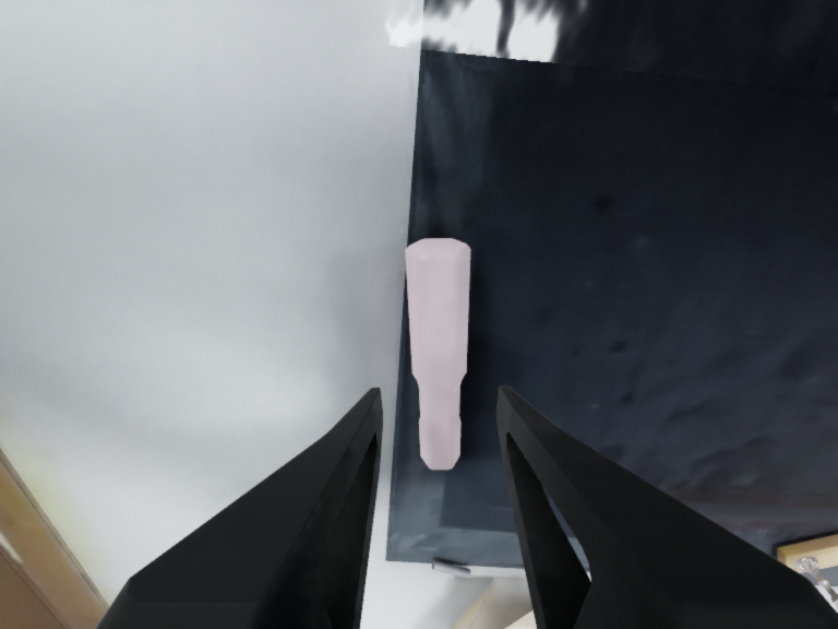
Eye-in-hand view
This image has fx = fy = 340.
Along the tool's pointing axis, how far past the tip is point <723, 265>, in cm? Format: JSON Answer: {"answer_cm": 3.9}
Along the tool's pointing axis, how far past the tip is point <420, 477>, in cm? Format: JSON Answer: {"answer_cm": 3.8}
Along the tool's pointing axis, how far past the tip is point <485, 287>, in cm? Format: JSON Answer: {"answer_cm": 3.9}
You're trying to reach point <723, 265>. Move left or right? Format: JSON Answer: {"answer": "right"}
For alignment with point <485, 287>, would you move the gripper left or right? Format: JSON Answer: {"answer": "right"}
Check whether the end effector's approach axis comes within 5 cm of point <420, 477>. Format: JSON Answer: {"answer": false}
